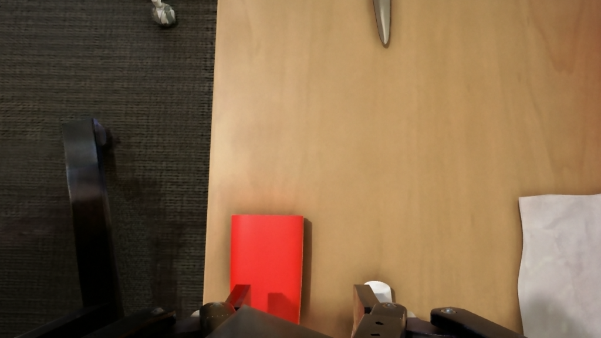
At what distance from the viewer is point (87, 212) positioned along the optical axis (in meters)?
0.919

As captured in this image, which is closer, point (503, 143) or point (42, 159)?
point (503, 143)

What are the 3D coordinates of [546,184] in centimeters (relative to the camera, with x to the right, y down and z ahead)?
(15.5, 1.0, 24.0)

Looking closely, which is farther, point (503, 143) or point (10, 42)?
point (10, 42)

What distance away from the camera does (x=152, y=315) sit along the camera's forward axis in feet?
0.409

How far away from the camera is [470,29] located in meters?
0.252

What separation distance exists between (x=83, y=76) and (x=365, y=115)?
3.431ft

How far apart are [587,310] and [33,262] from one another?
1.162 metres

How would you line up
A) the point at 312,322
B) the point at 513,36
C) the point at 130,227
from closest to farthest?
the point at 312,322 → the point at 513,36 → the point at 130,227

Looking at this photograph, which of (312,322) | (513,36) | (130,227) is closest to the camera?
(312,322)

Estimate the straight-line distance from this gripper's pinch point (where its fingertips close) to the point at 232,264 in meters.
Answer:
0.053

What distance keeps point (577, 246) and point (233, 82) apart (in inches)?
9.33

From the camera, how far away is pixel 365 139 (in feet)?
0.801

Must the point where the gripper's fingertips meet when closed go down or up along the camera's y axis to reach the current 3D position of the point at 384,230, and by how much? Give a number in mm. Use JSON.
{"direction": "up", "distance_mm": 26}

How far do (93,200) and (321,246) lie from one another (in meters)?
0.858

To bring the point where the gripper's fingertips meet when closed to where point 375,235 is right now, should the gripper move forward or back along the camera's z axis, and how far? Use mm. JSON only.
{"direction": "forward", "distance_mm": 55}

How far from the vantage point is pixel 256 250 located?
0.215m

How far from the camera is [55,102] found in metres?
1.038

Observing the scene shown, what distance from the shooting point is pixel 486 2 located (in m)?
0.255

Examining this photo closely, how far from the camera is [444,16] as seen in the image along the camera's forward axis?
0.253 m

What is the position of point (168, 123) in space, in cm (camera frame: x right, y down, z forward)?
(-35.7, -12.3, 103.0)

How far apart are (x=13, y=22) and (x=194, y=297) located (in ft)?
2.993

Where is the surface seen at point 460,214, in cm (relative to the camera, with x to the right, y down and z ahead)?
(10.0, 2.8, 23.8)

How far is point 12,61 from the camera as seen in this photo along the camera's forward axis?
1.052 m

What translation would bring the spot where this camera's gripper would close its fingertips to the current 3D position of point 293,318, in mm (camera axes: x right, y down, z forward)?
(-5, 19, 30)

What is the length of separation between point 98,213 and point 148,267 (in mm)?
188

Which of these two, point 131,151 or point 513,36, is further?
point 131,151
